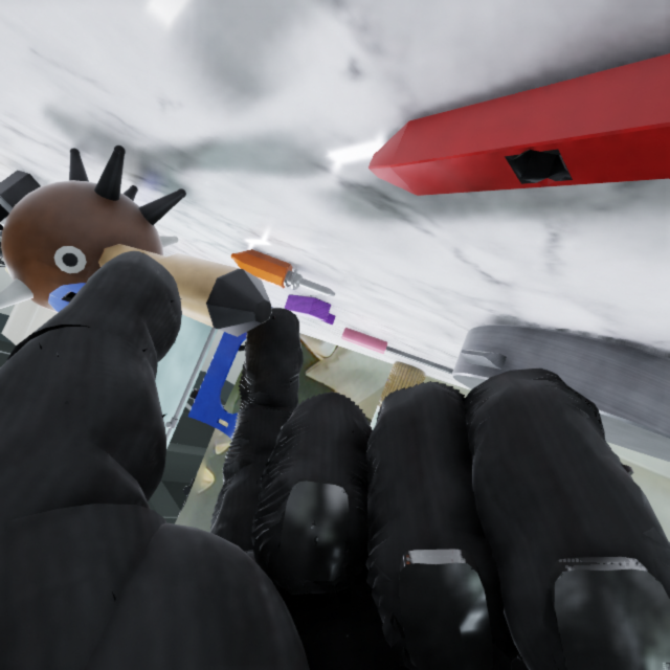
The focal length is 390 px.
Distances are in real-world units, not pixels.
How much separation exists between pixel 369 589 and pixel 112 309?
0.211ft

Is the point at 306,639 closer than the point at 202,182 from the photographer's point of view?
Yes

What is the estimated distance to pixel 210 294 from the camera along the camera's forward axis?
0.103m

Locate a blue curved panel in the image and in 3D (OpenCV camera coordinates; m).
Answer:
(213, 382), at (-0.174, 0.068, 0.554)

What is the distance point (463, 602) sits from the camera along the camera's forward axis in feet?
0.116

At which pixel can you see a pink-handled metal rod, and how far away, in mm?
(356, 337), 423 mm

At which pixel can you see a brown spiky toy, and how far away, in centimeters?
(87, 237), 14.6 centimeters

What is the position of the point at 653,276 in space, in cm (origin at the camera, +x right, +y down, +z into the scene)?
(7.8, -1.4, 9.5)

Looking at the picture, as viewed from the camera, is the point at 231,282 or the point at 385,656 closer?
the point at 385,656

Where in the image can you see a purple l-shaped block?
(308, 309)

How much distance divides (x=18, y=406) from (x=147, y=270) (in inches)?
1.62

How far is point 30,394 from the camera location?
47mm

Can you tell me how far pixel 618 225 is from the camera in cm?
8.1

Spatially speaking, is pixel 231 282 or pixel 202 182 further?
pixel 202 182

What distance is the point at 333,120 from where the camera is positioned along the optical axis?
84 millimetres

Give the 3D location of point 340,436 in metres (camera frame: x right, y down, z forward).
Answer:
(0.001, 0.017, 0.065)

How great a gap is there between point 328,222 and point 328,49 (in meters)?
0.079

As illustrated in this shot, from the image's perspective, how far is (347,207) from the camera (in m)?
0.125

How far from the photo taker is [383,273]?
18.1cm

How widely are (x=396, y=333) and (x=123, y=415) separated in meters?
0.306

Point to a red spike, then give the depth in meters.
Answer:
(497,140), 0.057 meters

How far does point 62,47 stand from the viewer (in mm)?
98
